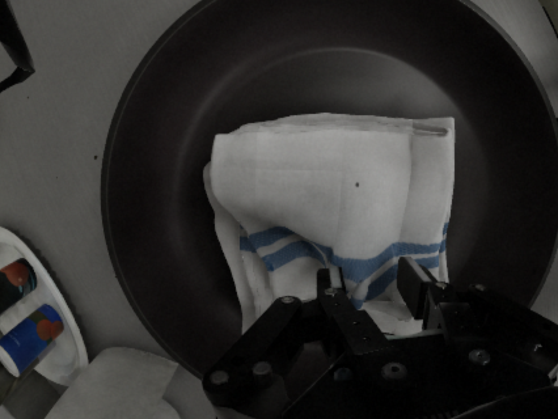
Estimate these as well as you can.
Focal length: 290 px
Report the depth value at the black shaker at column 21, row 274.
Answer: About 19.7 centimeters.
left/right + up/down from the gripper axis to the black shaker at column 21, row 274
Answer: Left by 34.4 centimeters and down by 3.1 centimeters.
